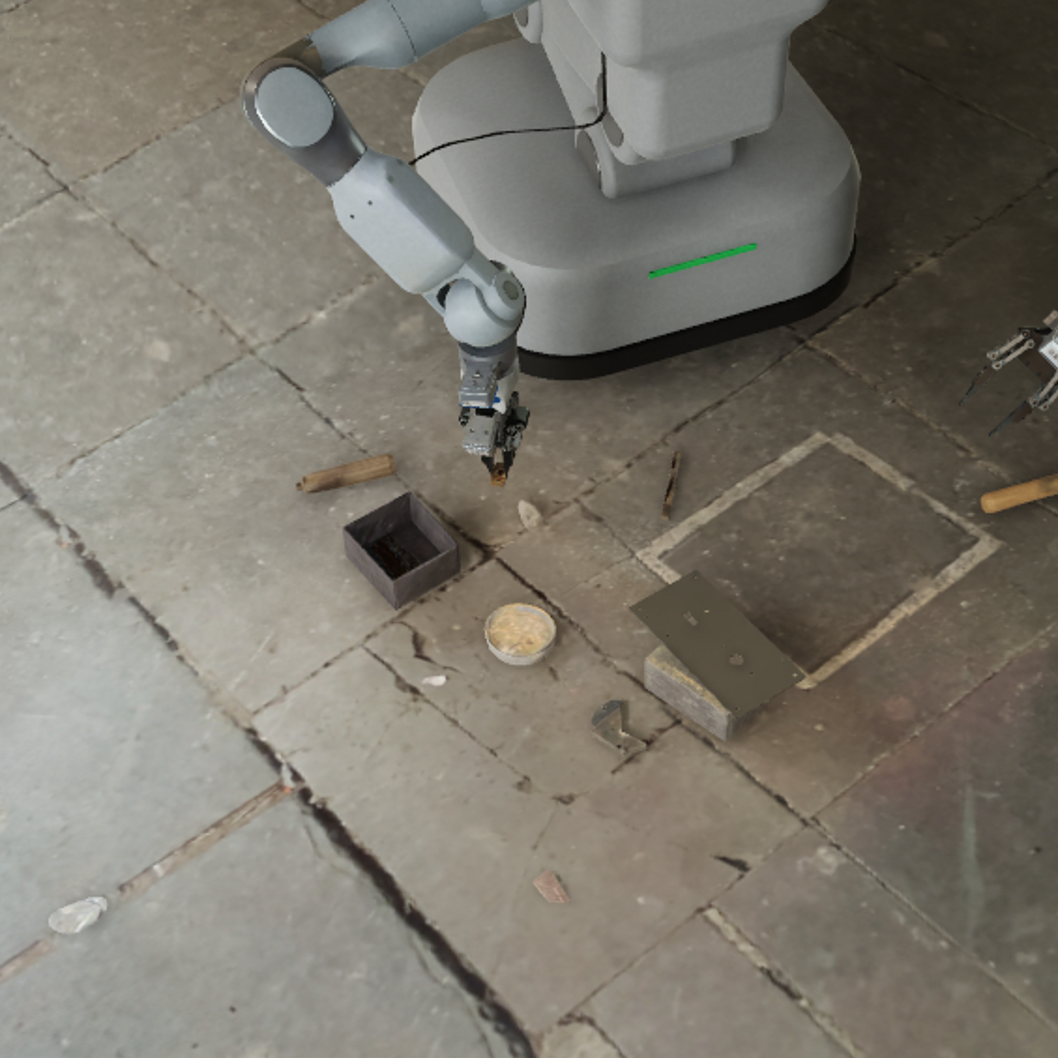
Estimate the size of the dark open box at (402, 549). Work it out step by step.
Actual span: about 13.3 cm
Endpoints: (361, 573), (443, 526)
Span in pixels = sqrt((443 - 361)^2 + (573 - 526)^2) = 95 px
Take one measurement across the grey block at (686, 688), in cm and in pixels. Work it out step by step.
Actual span: about 14.6 cm
Endpoints: (644, 665), (745, 722)
Span in pixels = sqrt((745 - 644)^2 + (722 - 665)^2) = 116 px
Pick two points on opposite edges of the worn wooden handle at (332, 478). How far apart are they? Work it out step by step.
Actual span: about 14.9 cm
Endpoints: (295, 488), (394, 463)
Span in pixels = sqrt((394 - 295)^2 + (488 - 463)^2) = 102 px
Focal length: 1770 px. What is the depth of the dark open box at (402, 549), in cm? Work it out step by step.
Distance from the camera = focal length * actual span / span in pixels = 1770 * 13.3 / 95 = 247.8 cm
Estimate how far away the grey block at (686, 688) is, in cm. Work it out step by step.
Distance from the camera = focal length * actual span / span in pixels = 1770 * 14.6 / 116 = 222.8 cm
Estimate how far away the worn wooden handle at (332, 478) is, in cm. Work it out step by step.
Distance from the camera = focal length * actual span / span in pixels = 1770 * 14.9 / 102 = 258.6 cm
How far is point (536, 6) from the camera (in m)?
2.61
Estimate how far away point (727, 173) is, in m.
2.51
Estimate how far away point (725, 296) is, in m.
2.55
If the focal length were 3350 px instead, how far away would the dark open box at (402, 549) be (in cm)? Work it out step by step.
Distance from the camera = focal length * actual span / span in pixels = 3350 * 13.3 / 95 = 469.0 cm
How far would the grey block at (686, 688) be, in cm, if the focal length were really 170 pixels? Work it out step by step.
Distance from the camera = focal length * actual span / span in pixels = 170 * 14.6 / 116 = 21.4 cm
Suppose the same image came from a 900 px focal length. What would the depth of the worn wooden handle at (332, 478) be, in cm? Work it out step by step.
Distance from the camera = focal length * actual span / span in pixels = 900 * 14.9 / 102 = 131.5 cm
